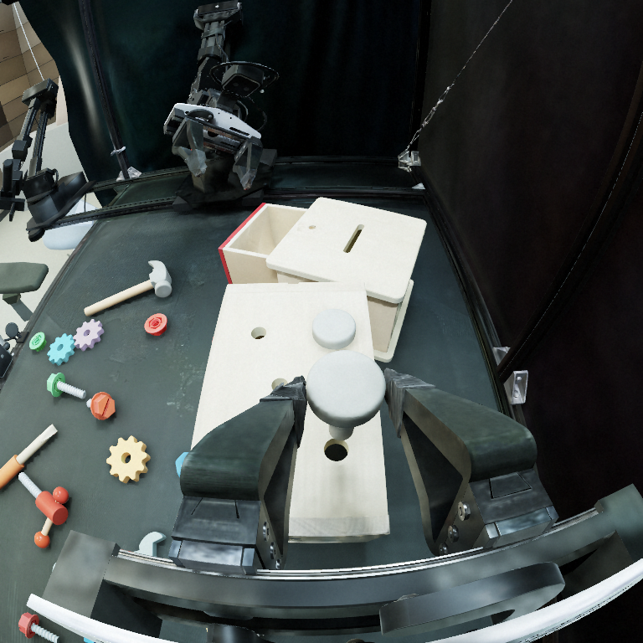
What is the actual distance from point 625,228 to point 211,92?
1.787ft

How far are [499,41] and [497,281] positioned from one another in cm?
32.8

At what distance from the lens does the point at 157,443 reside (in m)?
0.33

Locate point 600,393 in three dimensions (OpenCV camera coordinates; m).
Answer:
(0.229, 0.059, 0.203)

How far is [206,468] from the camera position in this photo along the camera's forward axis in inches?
2.71

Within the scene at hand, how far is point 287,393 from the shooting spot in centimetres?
12.4

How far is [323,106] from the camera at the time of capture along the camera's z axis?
644 millimetres

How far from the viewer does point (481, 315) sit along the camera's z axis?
0.41m

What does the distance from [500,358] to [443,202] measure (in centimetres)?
36.5

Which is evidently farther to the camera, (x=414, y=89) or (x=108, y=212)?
(x=108, y=212)

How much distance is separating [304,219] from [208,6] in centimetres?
60.3

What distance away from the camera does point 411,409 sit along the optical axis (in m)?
0.11

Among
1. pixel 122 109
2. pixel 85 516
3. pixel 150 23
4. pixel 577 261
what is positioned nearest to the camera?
pixel 577 261

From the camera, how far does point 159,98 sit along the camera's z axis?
60.3 cm

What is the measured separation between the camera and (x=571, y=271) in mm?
219

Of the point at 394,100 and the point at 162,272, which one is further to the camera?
the point at 394,100

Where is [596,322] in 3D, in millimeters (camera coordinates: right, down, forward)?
(229, 1, 212)
